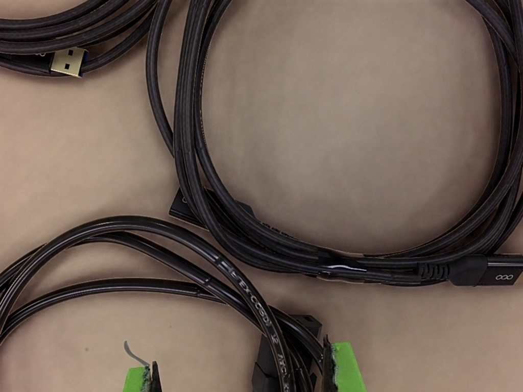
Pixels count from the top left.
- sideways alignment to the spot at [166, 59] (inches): left: 1
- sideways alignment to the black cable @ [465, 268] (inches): right: 4
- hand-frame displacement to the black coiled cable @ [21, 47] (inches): left: 3, up: 4, forward: 4
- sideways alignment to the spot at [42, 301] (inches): left: 3
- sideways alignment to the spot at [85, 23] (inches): left: 2
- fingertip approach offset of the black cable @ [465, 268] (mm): 54
